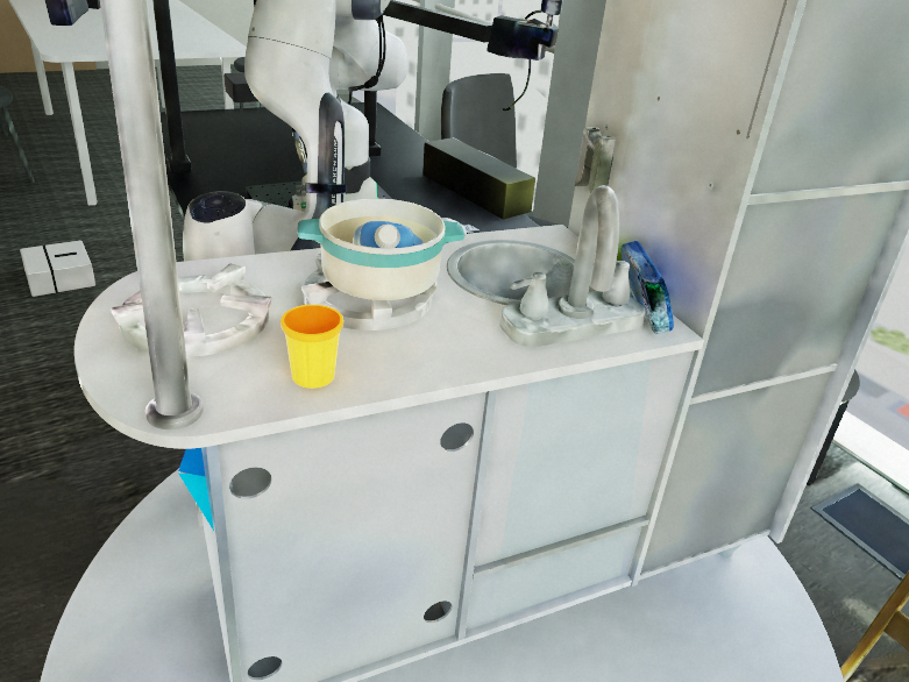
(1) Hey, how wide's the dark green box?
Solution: 0.132 meters
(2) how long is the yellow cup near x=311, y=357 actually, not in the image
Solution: 0.072 meters
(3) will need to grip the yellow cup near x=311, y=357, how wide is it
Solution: 0.040 meters
